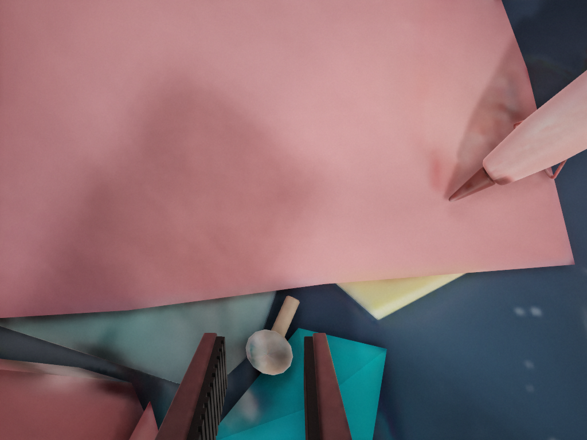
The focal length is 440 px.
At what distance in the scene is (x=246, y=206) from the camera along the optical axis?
7.16 inches

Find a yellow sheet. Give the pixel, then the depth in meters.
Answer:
(390, 294), 0.177 meters

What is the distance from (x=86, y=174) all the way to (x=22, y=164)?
0.03 metres

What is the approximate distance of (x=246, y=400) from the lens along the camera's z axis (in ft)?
0.56

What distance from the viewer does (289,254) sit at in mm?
179

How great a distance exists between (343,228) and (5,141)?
5.73 inches

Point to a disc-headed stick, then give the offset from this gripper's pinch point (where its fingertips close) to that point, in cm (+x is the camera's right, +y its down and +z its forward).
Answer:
[272, 356], offset (0.2, 0.0, 0.6)

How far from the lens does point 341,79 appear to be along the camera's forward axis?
19.3 cm

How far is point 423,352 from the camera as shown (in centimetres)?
17.4

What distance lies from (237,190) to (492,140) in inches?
4.37

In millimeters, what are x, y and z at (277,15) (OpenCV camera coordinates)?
(-7, -93, 198)

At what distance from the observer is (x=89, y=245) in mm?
177

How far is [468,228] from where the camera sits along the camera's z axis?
181 millimetres

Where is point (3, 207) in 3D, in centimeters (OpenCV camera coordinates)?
(-11.8, -0.5, 17.8)

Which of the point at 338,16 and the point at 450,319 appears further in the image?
the point at 338,16

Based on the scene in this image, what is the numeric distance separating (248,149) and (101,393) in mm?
109

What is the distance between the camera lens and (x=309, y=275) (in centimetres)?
17.8

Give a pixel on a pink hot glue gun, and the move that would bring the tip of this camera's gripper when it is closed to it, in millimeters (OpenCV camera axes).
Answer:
(550,124), offset (96, -82, -8)
